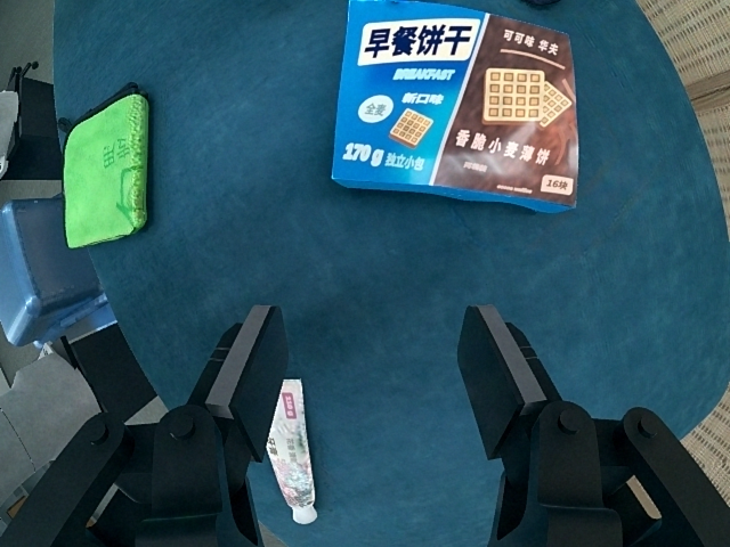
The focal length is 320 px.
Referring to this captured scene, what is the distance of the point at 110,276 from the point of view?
0.28 meters

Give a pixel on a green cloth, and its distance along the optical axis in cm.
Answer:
[88, 184], 23.0 cm

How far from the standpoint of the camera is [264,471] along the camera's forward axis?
0.983 ft

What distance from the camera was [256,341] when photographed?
0.226ft

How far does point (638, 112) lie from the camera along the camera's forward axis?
0.20 metres

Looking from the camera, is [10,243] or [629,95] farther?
[10,243]

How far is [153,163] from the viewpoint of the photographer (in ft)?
0.81

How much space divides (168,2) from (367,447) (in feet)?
1.72

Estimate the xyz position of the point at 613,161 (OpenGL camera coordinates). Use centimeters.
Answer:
(21.9, 9.9, -20.9)

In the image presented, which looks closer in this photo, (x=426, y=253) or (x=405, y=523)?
(x=426, y=253)

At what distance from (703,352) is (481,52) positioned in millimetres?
428

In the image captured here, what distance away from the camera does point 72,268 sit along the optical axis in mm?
371

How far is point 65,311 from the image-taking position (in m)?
0.37

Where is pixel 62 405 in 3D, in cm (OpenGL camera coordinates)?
(-40.2, -17.5, -25.9)

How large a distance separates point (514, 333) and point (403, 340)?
7.17 inches

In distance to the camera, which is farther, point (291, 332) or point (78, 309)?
point (78, 309)

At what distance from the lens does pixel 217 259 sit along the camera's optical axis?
0.844ft

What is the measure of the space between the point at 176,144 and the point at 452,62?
24.2cm
